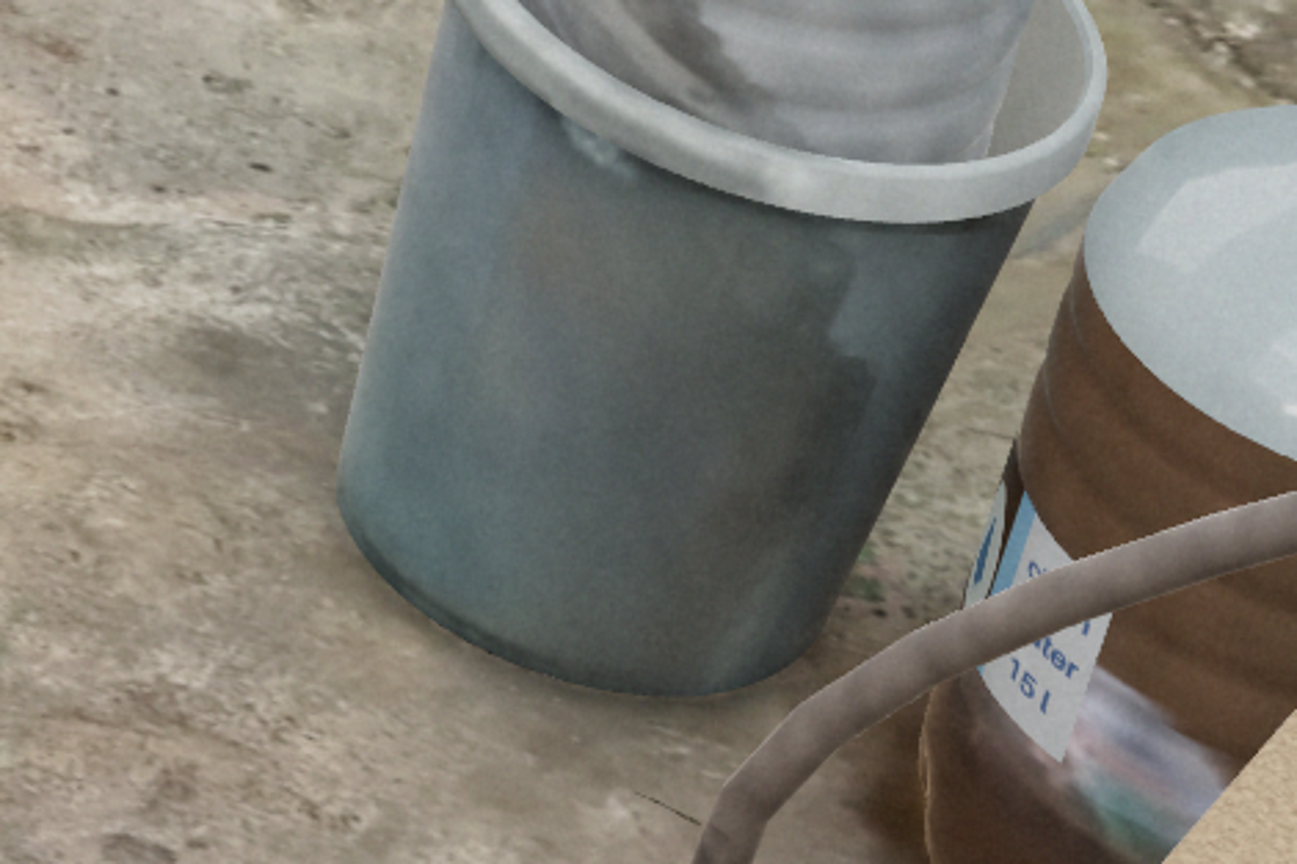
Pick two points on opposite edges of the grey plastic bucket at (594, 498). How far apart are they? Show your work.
Real size ≈ 25.7 cm
Opposite edges: (389, 241), (951, 371)
Apparent size = √((951 − 389)² + (371 − 241)²) = 577 px
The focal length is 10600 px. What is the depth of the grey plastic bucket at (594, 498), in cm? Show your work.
Depth = focal length × real size / apparent size = 10600 × 25.7 / 577 = 472.1 cm
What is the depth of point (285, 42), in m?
5.153
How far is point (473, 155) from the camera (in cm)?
466.0
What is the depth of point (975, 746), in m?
4.625
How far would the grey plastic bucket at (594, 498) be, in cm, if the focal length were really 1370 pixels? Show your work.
Depth = focal length × real size / apparent size = 1370 × 25.7 / 577 = 61.0 cm
